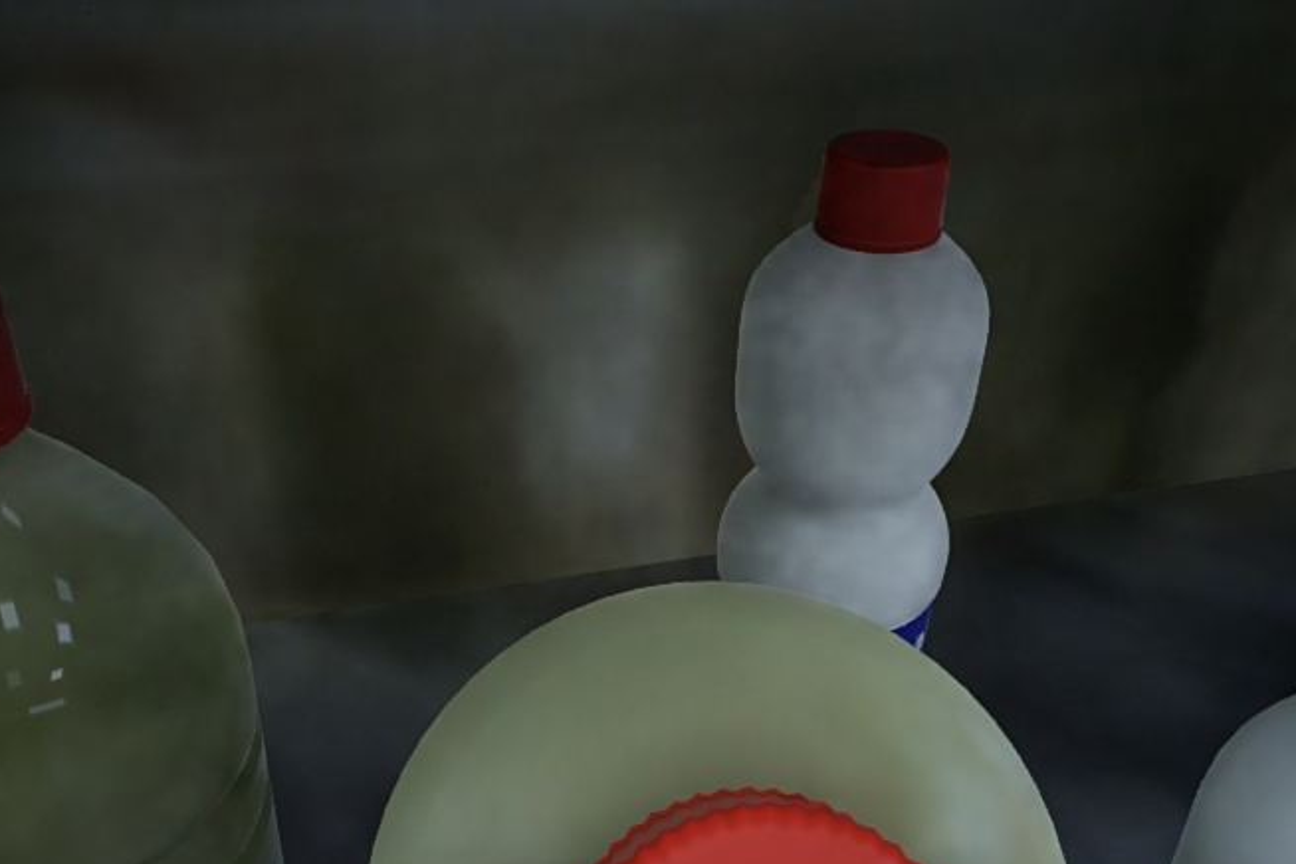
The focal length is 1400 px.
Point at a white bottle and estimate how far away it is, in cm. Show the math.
Location: (866, 391)
Edges: (735, 406), (956, 446)
Size in the image = √((956 − 735)² + (446 − 406)²) = 225 px
Real size ≈ 6.0 cm
Distance from the camera = focal length × real size / size in the image = 1400 × 6.0 / 225 = 37.3 cm
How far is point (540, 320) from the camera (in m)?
0.51
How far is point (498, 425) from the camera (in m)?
0.53
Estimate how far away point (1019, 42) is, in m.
0.50
